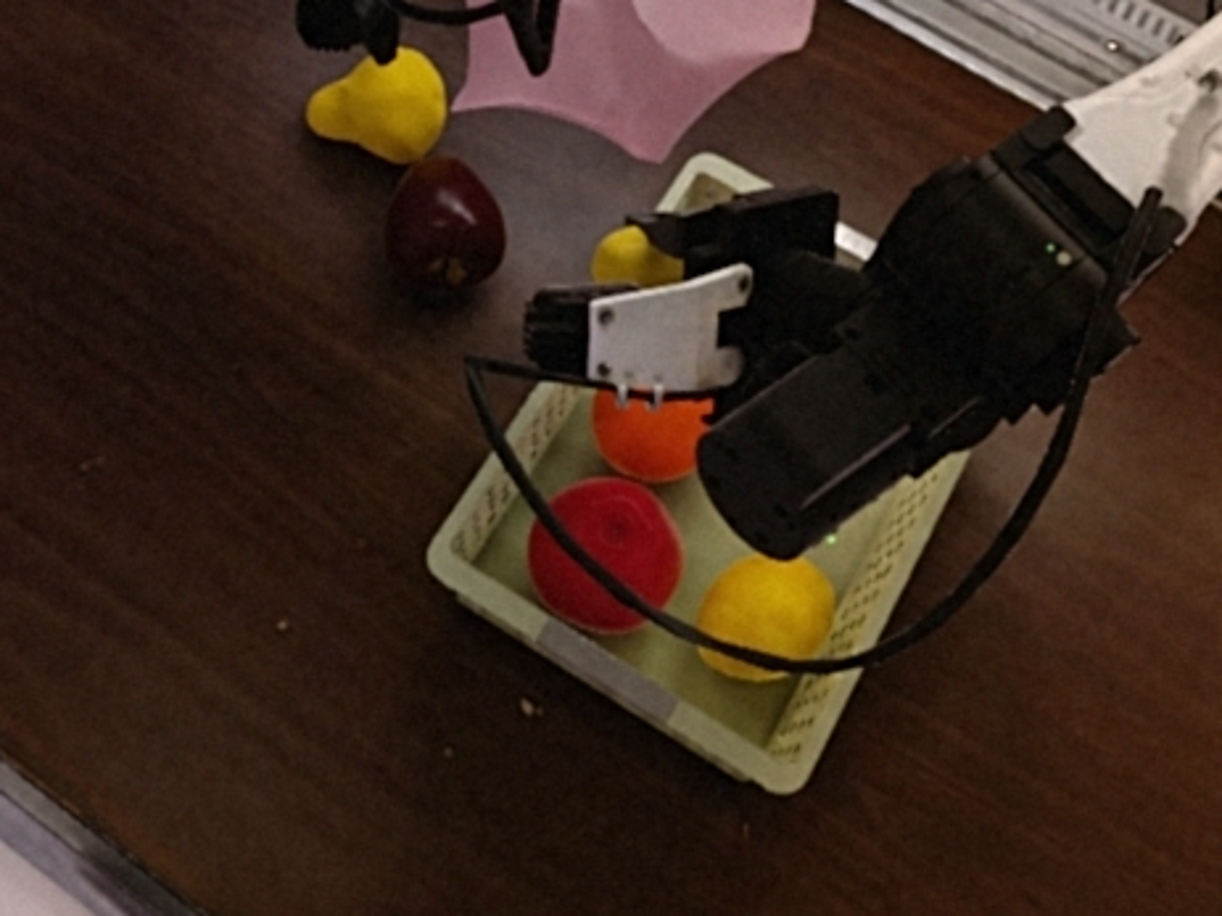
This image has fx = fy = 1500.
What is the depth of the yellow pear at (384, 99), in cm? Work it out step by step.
Real span: about 6.9 cm
Opposite edges: (338, 82), (443, 121)
Span in pixels = sqrt((443 - 338)^2 + (121 - 82)^2) = 112 px
Distance from the camera = focal length * real span / span in pixels = 1500 * 6.9 / 112 = 92.4 cm
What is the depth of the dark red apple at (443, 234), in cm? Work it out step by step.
Real span: about 8.0 cm
Opposite edges: (431, 158), (453, 292)
Span in pixels = sqrt((453 - 431)^2 + (292 - 158)^2) = 136 px
Distance from the camera = focal length * real span / span in pixels = 1500 * 8.0 / 136 = 88.2 cm
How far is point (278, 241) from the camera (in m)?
0.911
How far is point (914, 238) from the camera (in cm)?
52.1
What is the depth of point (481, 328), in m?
0.894
